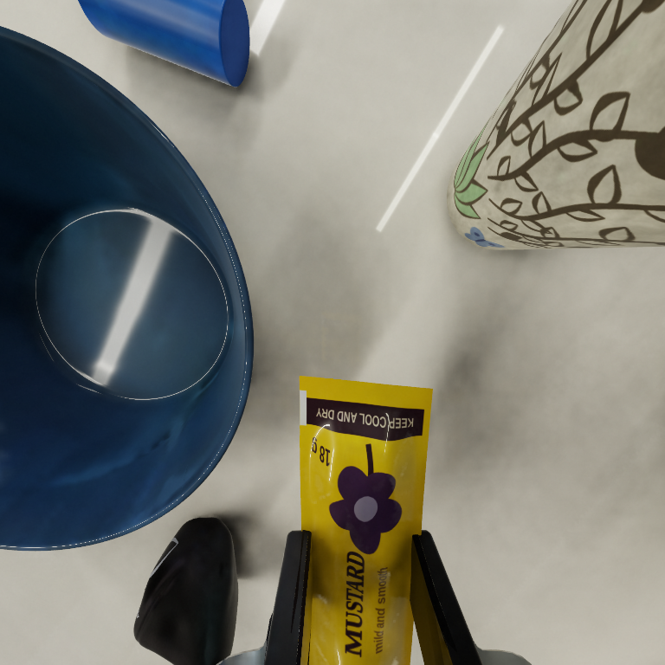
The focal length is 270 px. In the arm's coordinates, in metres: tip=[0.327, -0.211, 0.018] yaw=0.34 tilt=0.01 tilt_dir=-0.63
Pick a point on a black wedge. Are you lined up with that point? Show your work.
Black wedge: at (196, 558)
Where the gripper would land: (345, 419)
Error right in the image ~ -0.081 m
Error up in the image ~ -0.065 m
Image right, in the arm's axes = (cos(yaw), sin(yaw)) = (cos(0.34), sin(0.34)) = (0.943, 0.333)
Image up, in the arm's axes = (-sin(yaw), cos(yaw)) = (-0.333, 0.943)
Move = error right * image right + error up * image up = -0.081 * (0.943, 0.333) + (-0.065) * (-0.333, 0.943) = (-0.055, -0.088) m
Goal = tip + move = (0.327, -0.211) + (-0.055, -0.088) = (0.272, -0.299) m
Distance to move = sqrt((-0.055)**2 + (-0.088)**2) = 0.104 m
Lined up (within 0.02 m)? 0.104 >= 0.02, so no
